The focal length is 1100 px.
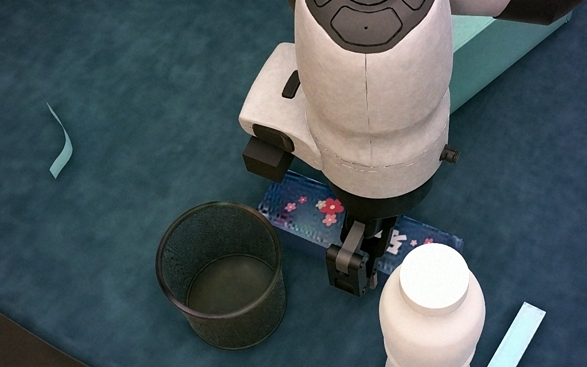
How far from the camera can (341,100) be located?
587 millimetres

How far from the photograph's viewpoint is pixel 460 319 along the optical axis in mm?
639

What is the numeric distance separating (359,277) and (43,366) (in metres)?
1.012

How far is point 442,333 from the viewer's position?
0.640 metres

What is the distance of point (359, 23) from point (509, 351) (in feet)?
1.235

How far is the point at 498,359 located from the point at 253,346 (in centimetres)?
18.9

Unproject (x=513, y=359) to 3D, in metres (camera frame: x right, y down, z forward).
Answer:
(0.166, 0.133, 0.830)

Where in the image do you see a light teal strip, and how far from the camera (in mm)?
(57, 164), 933 mm

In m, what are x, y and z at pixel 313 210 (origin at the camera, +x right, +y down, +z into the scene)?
(0.016, 0.021, 0.866)

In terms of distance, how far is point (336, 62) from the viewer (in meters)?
0.561

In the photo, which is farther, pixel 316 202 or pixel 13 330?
pixel 13 330

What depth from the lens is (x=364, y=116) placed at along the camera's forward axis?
23.43 inches

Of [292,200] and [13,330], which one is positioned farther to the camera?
[13,330]

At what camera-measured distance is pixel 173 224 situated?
2.636ft

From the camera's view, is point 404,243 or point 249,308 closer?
point 249,308

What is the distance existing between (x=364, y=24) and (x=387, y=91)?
43mm

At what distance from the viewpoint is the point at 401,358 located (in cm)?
68.4

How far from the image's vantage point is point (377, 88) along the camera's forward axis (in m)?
0.570

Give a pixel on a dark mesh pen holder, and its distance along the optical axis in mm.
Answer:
(250, 288), 879 mm
